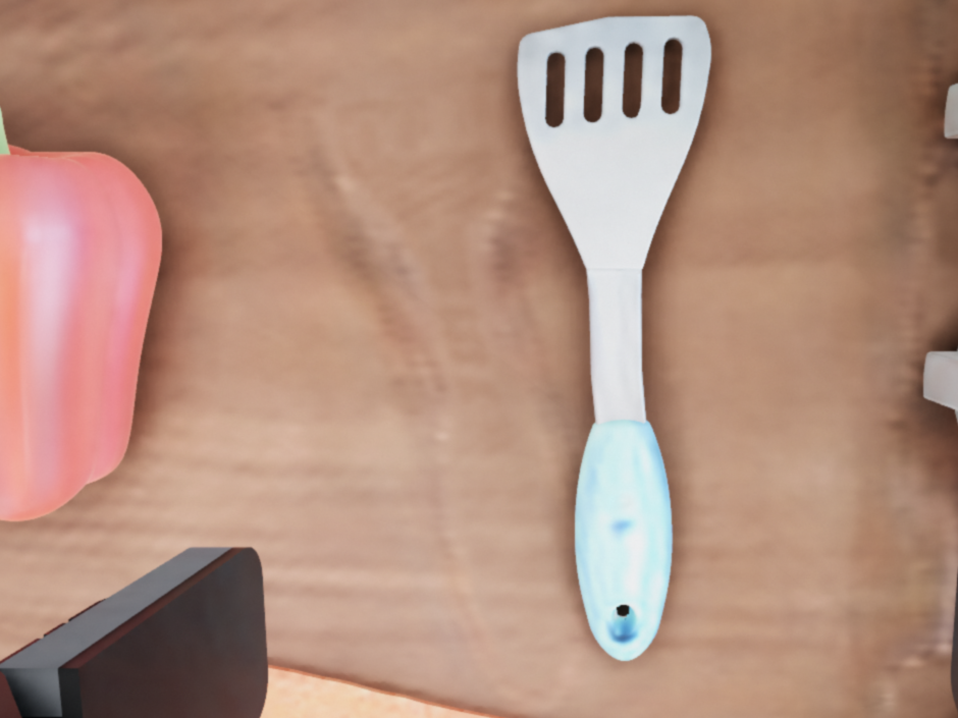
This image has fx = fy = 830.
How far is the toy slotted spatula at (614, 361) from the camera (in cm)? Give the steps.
Physical span ≈ 12.6 cm
Endpoints: (614, 17), (614, 657)
Apparent span = 657 - 17 = 640 px
Depth = focal length · physical span / apparent span = 830 · 12.6 / 640 = 16.3 cm
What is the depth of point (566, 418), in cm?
17.1
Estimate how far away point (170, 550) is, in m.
0.17
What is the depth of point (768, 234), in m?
0.17
